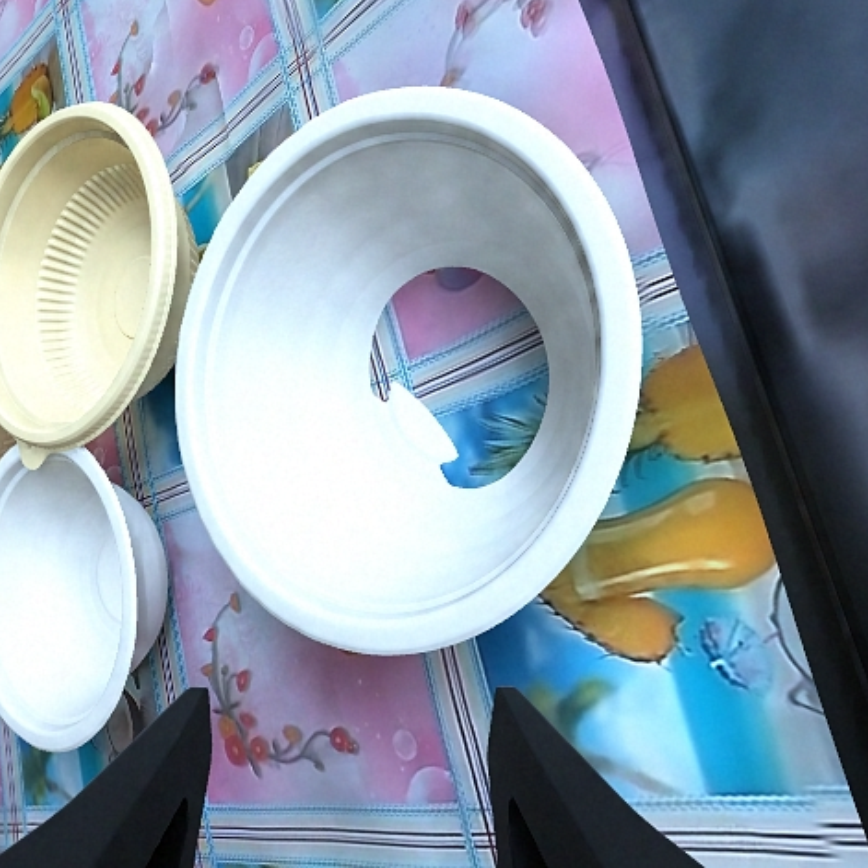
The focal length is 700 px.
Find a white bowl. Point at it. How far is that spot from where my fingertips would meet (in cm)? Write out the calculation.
Where the fingertips would meet: at (349, 720), depth ≈ 10.7 cm
White bowl: at (345, 472), depth ≈ 25.5 cm
Forward = object depth − fingertip depth = 25.5 − 10.7 = 14.8 cm
Right of the fingertips ≈ -0.6 cm
Down from the fingertips ≈ -2.8 cm
Total distance = √(forward² + right² + down²) = √(14.8² + (-0.6)² + (-2.8)²) = 15.1 cm
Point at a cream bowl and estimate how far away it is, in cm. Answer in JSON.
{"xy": [107, 327], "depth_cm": 35.8}
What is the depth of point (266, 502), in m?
0.236
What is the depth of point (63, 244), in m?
0.360
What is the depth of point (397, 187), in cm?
22.0
